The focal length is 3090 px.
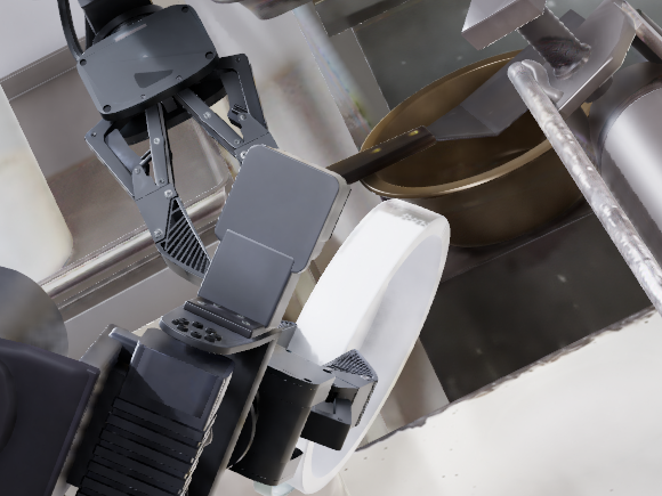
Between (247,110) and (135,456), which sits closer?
(135,456)

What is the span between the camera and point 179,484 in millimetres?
1342

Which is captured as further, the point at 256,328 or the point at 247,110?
the point at 247,110

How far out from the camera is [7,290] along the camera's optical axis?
4.465 ft

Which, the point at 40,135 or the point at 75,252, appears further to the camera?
the point at 40,135

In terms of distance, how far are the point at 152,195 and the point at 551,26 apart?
0.256 metres

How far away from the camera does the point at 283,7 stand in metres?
2.260

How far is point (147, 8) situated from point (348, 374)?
0.404 meters

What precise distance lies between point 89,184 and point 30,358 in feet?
7.404

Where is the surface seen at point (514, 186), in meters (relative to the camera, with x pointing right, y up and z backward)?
(0.124, 0.042, -2.092)

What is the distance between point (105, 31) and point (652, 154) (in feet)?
1.139

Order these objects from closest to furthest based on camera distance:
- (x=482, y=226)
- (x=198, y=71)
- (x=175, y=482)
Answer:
(x=175, y=482) → (x=198, y=71) → (x=482, y=226)

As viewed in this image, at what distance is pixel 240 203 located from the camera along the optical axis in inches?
54.93

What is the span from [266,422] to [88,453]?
0.122m

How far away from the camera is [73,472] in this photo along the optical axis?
1.347 m

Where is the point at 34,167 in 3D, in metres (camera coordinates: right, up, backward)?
(-0.321, 0.088, -3.350)

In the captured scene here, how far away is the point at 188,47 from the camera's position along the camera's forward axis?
1844 mm

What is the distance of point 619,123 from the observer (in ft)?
5.936

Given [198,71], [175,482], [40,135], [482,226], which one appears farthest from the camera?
[40,135]

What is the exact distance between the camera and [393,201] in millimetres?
1668

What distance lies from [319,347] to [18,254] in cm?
174.8

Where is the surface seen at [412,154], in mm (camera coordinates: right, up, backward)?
(57, 65, -2153)

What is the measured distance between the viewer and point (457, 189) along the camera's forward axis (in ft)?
6.815
